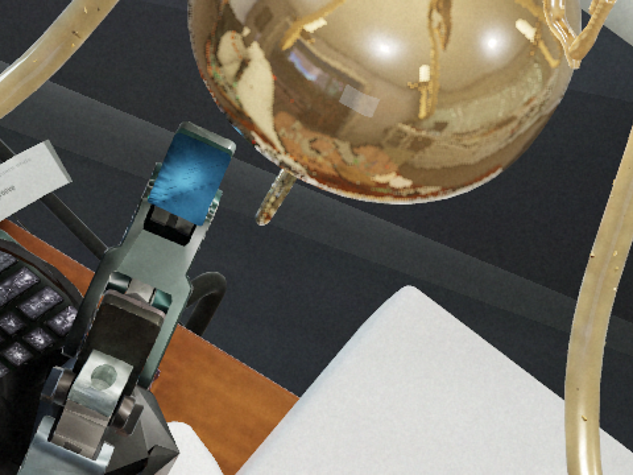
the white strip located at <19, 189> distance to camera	206.8 centimeters
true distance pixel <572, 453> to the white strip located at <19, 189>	118.8 centimeters
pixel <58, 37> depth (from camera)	89.6 centimeters
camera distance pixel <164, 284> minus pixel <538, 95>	22.5 centimeters
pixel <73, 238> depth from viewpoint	308.1 centimeters
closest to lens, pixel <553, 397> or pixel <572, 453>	pixel <572, 453>
